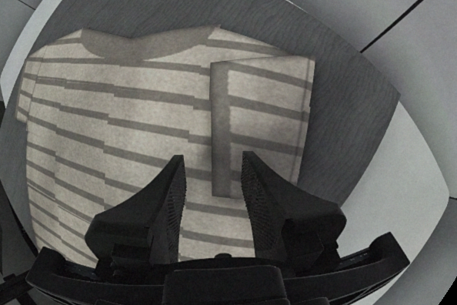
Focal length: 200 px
Prompt: In this picture, the spot at pixel (295,99) is left of the gripper or right?
Response: Right

Prompt: How far does the hand need to go straight ahead to be even with the spot at pixel (313,70)? (Unit: centimetres)
Response: 4.1 cm

Prompt: left/right distance from the fingertips to the spot at pixel (98,18)
(Unit: centimetres)
Response: Left: 13.3 cm

Prompt: In the wrist cam, what up/down offset separates the end effector's pointing axis from the spot at pixel (295,99)? (Unit: centimetres)
Response: Up: 3.5 cm

